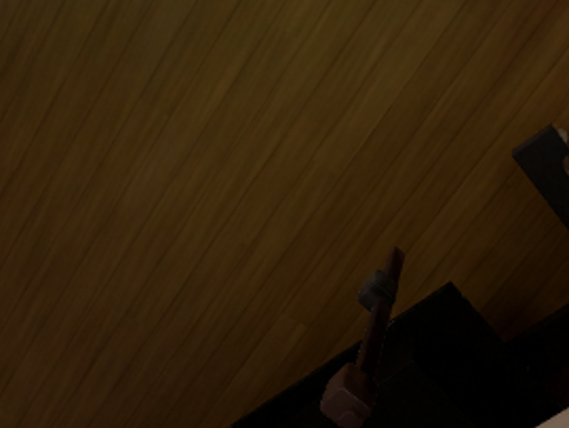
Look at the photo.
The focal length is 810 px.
1. Does the spot at <163, 388> or the spot at <420, 412> sit farther from the camera? Reply in plain English.
As for the spot at <163, 388> and the spot at <420, 412>, the farther away is the spot at <163, 388>.
2. Depth to the spot at <504, 254>, please. Answer in m. No need to be exact. Reply in plain English.
The image puts the spot at <504, 254> at a depth of 1.3 m.
3. What's the z-distance of the spot at <511, 186> from the camera, in m? No need to be exact. Reply in plain English.
The scene depth at the spot at <511, 186> is 1.3 m.
4. Now find how far the spot at <340, 41> is from the spot at <511, 186>. Answer in m. No need to be exact. Reply in plain English.
A string stretched from the spot at <511, 186> to the spot at <340, 41> would measure 0.4 m.
5. Depth of the spot at <226, 171> from the viewer, in m? No need to be exact. Reply in plain English.
The spot at <226, 171> appears at a camera distance of 1.4 m.
6. From the camera, how far is the spot at <340, 41>, in m? No need to be exact. Reply in plain English.
Relative to the camera, the spot at <340, 41> sits at a depth of 1.3 m.
